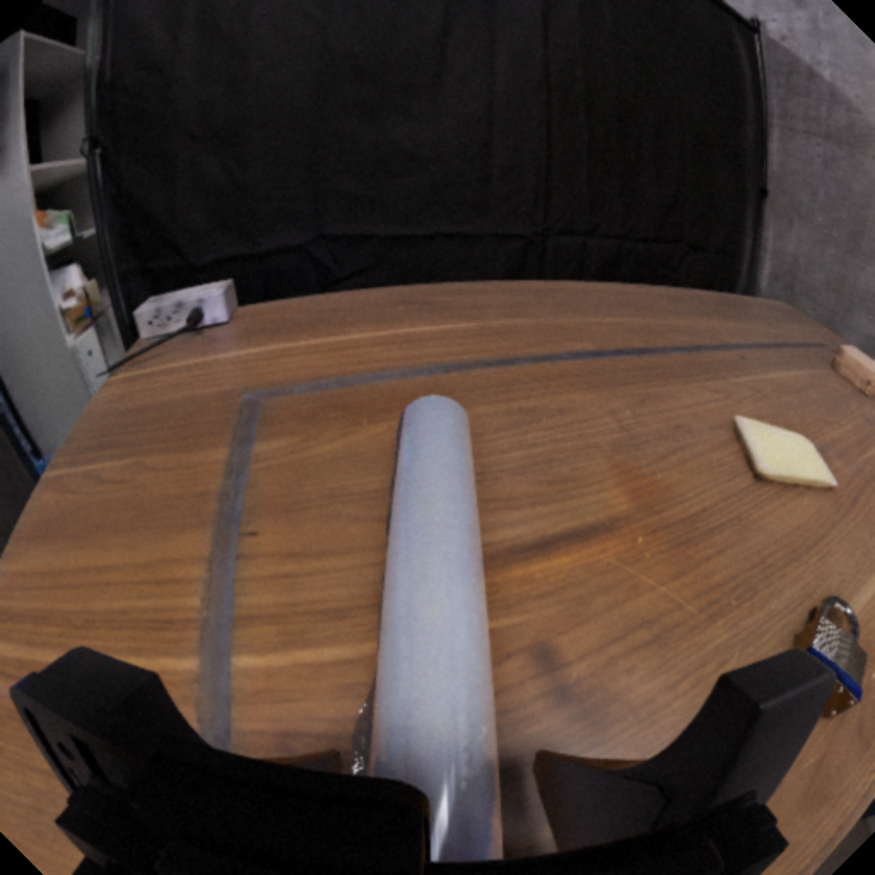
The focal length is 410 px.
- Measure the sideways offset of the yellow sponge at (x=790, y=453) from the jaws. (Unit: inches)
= right: 12.5
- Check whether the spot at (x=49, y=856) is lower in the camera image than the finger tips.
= yes
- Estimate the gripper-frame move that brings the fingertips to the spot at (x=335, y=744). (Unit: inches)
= left: 1.7, down: 0.4 and forward: 0.6
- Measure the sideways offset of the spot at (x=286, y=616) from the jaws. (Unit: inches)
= left: 3.0
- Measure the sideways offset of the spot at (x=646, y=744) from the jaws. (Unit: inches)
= right: 3.7
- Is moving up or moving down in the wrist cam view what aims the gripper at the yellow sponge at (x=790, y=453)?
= up
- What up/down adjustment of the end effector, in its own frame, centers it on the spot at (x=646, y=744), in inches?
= down: 0.7
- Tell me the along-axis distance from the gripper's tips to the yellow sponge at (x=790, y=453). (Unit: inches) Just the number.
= 6.3
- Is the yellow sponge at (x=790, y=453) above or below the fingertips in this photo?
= above
